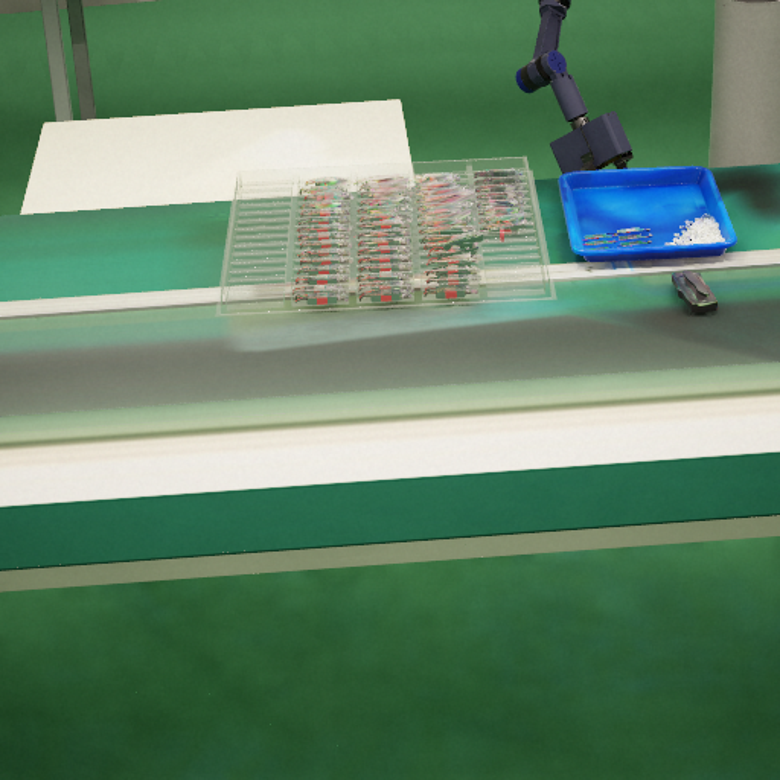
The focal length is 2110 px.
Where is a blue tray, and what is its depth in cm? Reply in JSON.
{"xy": [671, 195], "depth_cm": 344.6}
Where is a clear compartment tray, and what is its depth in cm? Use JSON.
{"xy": [265, 287], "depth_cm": 318.5}
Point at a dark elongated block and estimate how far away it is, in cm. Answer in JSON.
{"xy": [695, 291], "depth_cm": 309.4}
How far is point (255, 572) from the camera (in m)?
2.560
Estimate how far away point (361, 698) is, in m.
3.531
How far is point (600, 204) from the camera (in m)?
3.425
